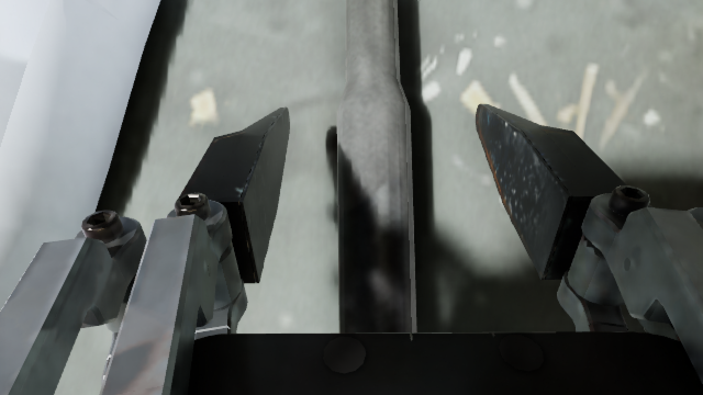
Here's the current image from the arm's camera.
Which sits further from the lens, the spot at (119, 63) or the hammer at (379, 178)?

the spot at (119, 63)

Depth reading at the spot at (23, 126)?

11.7 cm

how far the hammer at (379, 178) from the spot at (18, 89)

10.2 cm

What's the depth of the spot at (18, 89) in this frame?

11.5 cm

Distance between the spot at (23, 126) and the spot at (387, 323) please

11.4 cm

